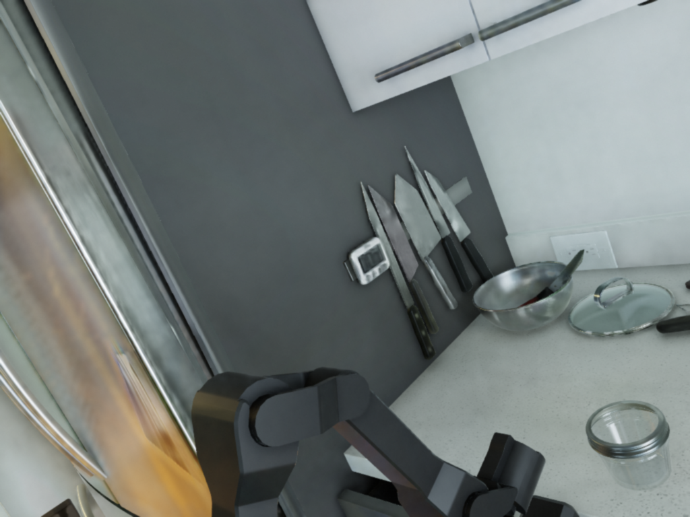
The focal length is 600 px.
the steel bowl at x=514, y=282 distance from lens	1.252 metres
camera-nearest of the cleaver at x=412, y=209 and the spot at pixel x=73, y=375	the spot at pixel x=73, y=375
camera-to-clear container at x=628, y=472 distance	0.681 metres
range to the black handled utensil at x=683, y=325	0.925 metres
